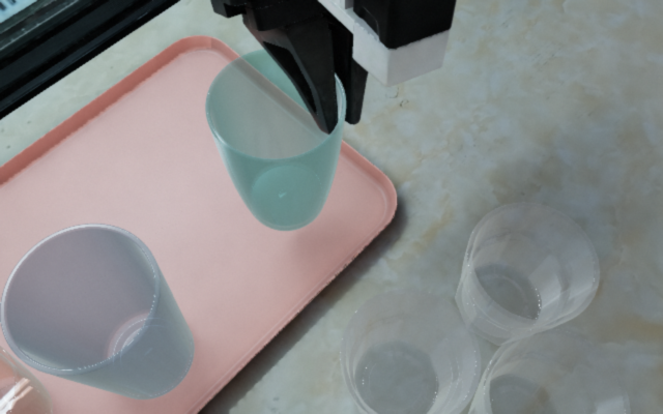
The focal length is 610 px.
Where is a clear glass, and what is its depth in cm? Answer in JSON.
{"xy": [501, 279], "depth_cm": 46.9}
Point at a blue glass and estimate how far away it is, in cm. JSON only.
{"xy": [89, 290], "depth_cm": 39.5}
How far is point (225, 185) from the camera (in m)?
0.509
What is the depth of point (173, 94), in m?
0.550
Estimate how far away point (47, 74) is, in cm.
56.1
